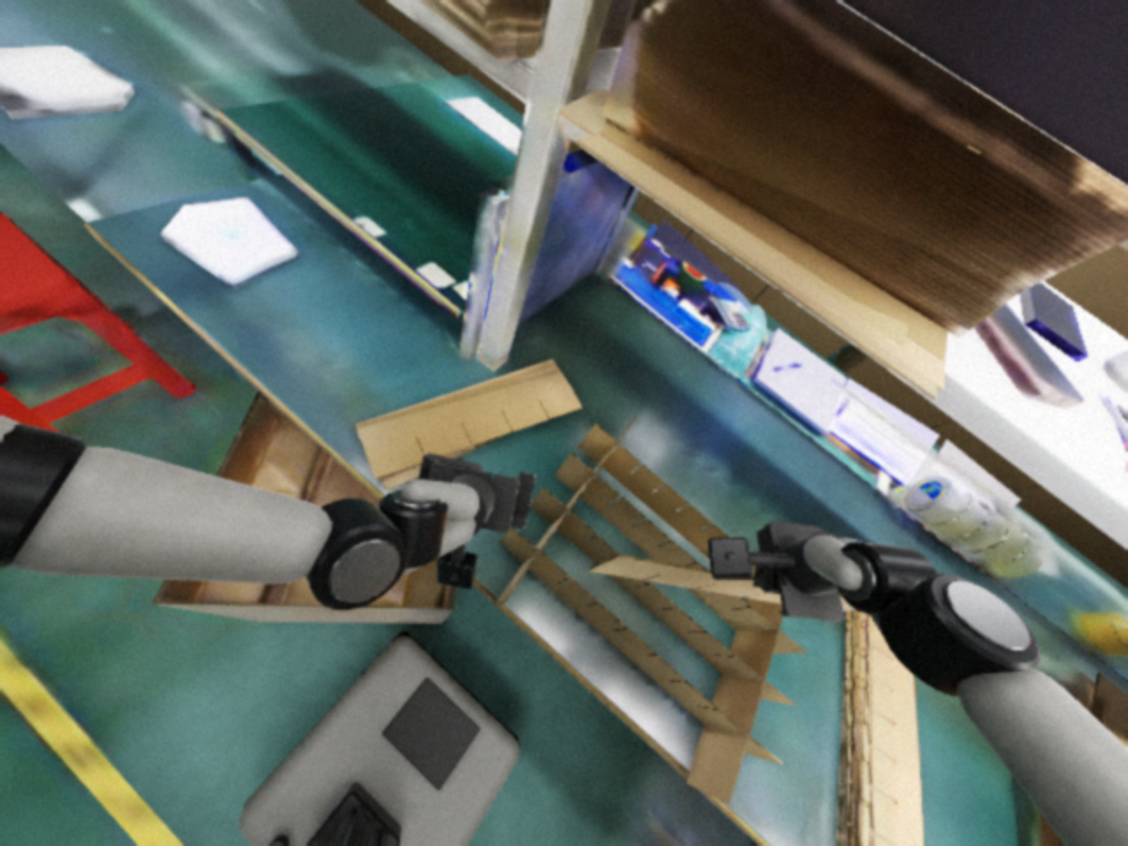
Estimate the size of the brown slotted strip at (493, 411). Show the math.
Physical span ≈ 42.2 cm
Edge pixels: (366, 454), (570, 386)
Span in the image = √((570 - 366)² + (454 - 386)²) = 215 px
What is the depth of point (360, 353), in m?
0.773
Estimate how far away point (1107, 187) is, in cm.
30.0
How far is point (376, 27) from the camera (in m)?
1.427
